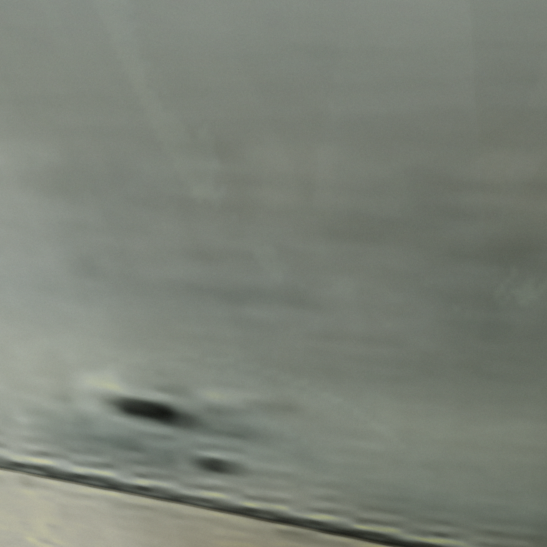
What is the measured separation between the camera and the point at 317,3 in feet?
0.21

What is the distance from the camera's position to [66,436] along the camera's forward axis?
11.5 cm

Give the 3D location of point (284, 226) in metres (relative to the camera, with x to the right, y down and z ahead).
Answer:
(0.001, -0.004, 0.079)

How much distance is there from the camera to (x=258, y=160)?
74 mm

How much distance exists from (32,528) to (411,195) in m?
0.09

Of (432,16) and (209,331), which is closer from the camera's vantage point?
(432,16)

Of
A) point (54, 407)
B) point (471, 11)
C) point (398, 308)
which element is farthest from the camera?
point (54, 407)

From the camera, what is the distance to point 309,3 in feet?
0.21

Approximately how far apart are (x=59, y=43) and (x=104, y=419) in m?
0.05

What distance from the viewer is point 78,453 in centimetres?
11.8

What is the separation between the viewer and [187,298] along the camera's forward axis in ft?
0.29

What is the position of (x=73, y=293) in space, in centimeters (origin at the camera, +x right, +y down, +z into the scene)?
(-1.8, 0.2, 9.2)

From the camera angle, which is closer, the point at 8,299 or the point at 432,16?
the point at 432,16

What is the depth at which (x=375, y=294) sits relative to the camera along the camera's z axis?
0.08 metres

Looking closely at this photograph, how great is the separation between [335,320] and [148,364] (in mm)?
22

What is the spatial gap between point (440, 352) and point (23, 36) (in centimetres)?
4.3

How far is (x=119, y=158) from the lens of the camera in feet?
0.25

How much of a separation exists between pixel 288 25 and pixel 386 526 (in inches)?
2.75

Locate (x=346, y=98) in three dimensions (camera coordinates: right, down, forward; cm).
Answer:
(0.5, -1.1, 6.8)

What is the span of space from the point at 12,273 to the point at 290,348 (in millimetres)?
26

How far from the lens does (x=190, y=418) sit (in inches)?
4.18

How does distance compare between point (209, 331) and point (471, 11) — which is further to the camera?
point (209, 331)

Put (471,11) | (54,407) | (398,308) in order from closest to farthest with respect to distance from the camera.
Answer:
(471,11) → (398,308) → (54,407)
